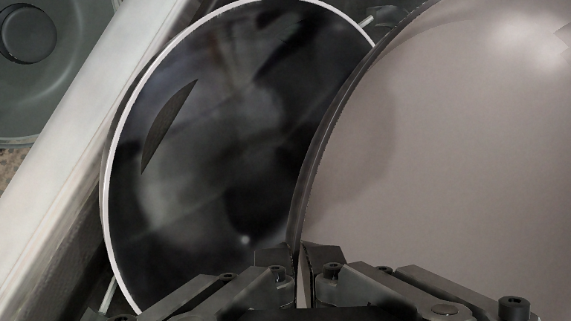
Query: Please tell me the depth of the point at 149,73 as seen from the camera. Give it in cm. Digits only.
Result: 30.3
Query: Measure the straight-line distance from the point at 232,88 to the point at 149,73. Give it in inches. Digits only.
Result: 4.5
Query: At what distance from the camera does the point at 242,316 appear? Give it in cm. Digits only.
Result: 14.0
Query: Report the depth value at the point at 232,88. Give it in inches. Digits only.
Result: 16.2
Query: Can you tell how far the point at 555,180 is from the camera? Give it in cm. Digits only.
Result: 32.5
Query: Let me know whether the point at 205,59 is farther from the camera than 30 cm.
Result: yes
